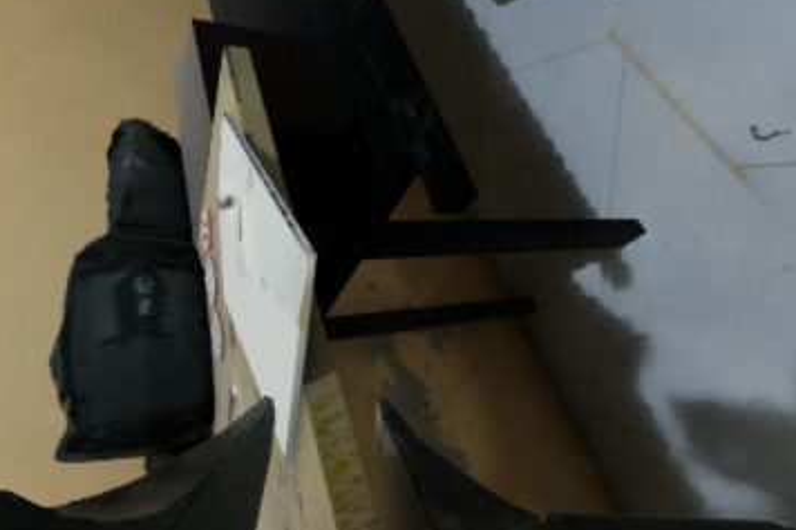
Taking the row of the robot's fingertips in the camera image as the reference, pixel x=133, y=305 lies above it.
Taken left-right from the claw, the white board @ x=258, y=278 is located 0.043 m left.
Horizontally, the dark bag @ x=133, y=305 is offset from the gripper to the left.
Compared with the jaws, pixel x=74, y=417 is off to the left.
